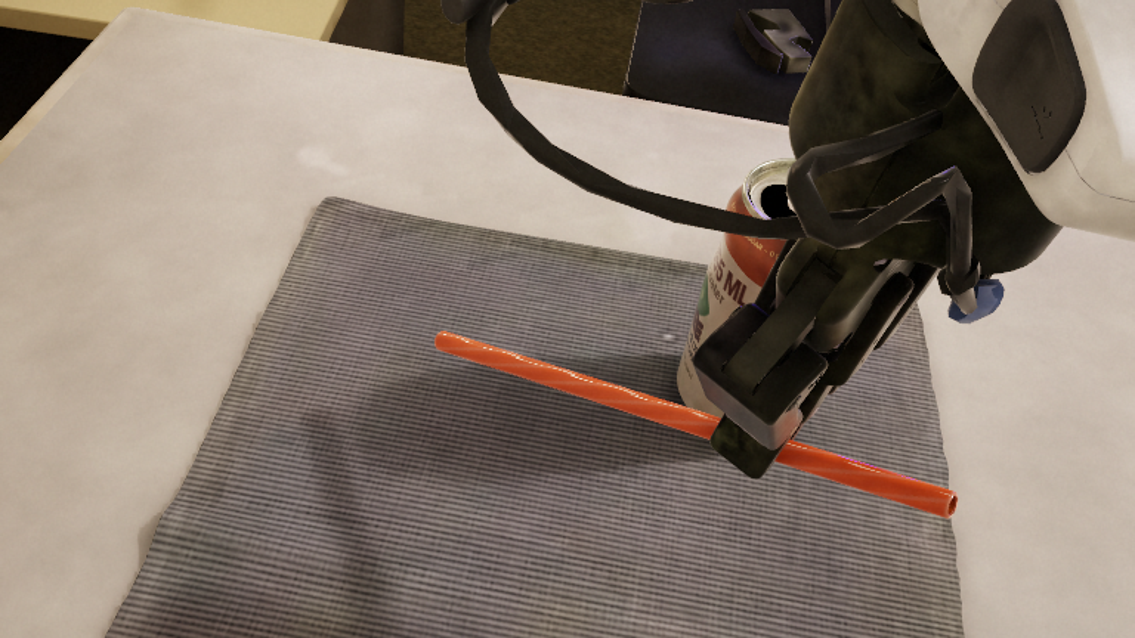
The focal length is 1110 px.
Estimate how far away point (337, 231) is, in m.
0.585
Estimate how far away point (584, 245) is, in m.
0.600
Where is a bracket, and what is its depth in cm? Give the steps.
Position in the image: (772, 45)
Opposite edges: (740, 41), (812, 41)
Apparent span = 812 - 740 = 72 px
Physical span ≈ 5.2 cm
Depth = focal length * physical span / apparent span = 1110 * 5.2 / 72 = 80.2 cm
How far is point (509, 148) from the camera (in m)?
0.661
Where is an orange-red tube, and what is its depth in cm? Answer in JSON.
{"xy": [584, 383], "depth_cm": 42.3}
